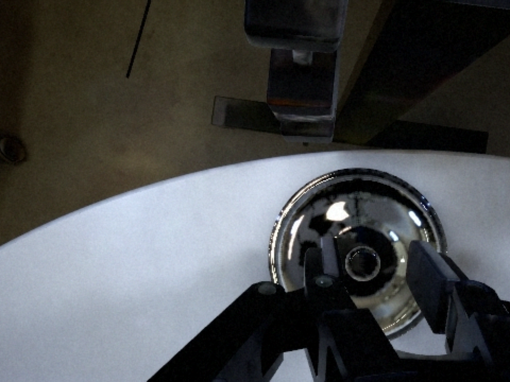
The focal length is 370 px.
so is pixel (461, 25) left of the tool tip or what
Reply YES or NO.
NO
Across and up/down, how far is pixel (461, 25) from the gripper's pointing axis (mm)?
right: 82 mm; up: 115 mm
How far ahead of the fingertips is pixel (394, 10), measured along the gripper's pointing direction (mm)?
roughly 130 mm
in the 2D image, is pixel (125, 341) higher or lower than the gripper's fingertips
lower
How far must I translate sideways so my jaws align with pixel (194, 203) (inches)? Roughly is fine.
left: 3 in
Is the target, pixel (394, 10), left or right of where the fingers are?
right
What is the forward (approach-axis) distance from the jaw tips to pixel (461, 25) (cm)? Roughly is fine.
roughly 14 cm
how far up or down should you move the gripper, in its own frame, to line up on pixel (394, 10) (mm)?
up: 125 mm
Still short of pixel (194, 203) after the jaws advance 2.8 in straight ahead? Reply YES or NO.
NO
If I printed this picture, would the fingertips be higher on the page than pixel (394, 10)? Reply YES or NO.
NO
